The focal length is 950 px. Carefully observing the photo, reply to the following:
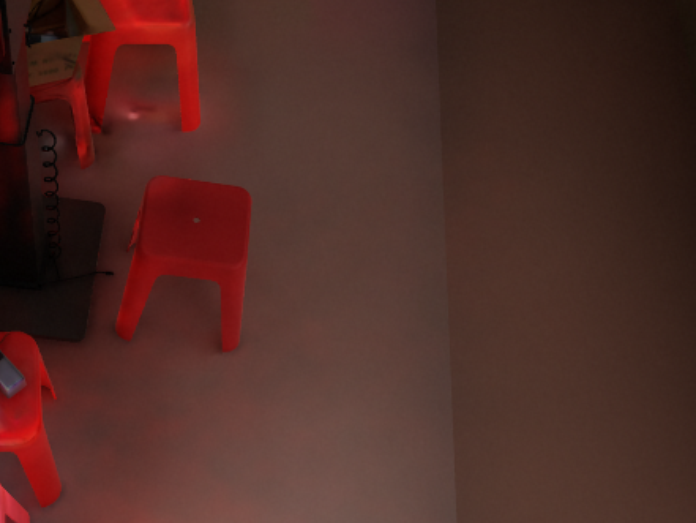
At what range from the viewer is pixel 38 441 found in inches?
87.78

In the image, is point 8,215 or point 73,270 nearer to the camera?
point 8,215

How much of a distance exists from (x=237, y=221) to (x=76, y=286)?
60.2 centimetres

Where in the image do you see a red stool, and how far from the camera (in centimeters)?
(171, 201), 258.4 centimeters

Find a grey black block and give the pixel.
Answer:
[10,376]

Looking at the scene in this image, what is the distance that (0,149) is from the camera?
2.231 meters

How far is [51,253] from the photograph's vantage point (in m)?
2.833

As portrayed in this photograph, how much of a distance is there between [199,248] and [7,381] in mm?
617

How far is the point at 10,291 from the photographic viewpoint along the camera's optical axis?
2784 millimetres

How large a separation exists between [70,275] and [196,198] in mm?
540

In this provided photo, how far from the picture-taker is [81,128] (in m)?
2.931

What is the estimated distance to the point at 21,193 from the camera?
7.846 feet

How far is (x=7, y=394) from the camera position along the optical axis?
7.184 ft

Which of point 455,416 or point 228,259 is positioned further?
point 455,416

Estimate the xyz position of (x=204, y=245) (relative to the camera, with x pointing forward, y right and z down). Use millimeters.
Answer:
(2540, -388, -42)

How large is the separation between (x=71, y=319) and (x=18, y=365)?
0.533m

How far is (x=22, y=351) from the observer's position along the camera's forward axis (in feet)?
7.483

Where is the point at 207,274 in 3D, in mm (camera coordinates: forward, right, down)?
(2551, -381, 34)

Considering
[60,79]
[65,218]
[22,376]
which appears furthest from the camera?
[65,218]
